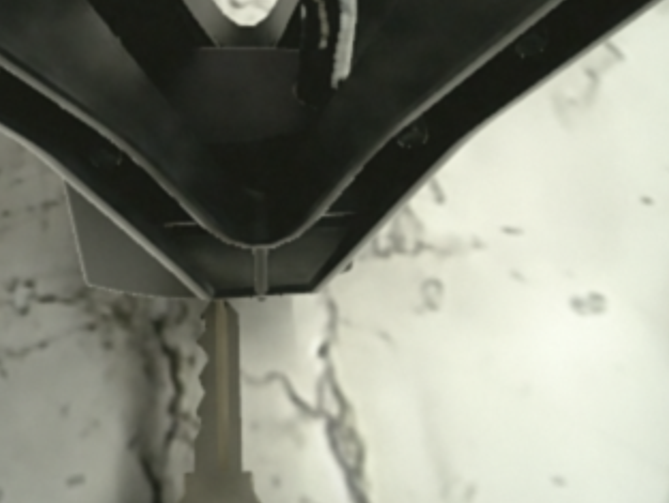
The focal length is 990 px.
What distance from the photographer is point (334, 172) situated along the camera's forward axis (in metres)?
0.084

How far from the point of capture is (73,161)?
78mm

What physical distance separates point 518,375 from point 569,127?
41 mm

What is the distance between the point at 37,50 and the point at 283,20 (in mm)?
43

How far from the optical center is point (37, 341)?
0.128 metres

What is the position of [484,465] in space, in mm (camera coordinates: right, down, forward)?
(18, 26, 127)

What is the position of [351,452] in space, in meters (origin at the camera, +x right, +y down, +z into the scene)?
(0.002, 0.025, 0.126)

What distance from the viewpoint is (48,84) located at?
0.064m

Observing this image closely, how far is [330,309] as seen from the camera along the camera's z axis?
0.439 ft

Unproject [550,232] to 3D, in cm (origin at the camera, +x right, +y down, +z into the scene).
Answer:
(3.0, -0.3, 14.2)

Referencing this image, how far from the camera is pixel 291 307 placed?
13.3 cm

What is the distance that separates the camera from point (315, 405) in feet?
0.419

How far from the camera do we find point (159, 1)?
9.6 centimetres

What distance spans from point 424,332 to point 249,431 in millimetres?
27

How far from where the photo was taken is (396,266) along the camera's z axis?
0.138 metres
